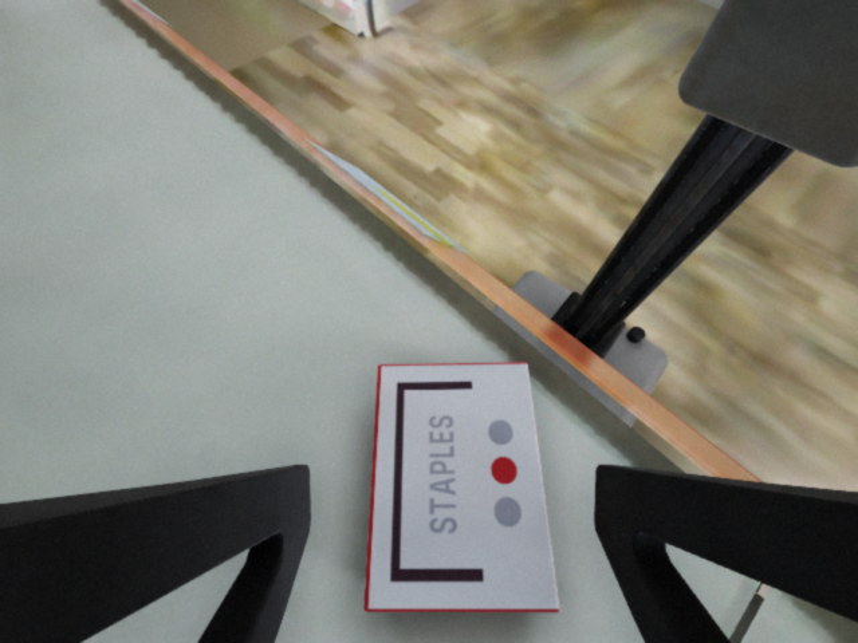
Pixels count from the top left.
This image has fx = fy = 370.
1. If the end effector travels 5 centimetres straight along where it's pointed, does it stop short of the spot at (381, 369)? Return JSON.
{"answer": false}
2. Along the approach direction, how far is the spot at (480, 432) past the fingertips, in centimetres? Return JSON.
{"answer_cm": 1.1}
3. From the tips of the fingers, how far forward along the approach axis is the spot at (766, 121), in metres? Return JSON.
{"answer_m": 0.250}
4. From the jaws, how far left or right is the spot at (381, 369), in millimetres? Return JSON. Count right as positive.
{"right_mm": -18}
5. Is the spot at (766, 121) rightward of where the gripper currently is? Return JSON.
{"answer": true}
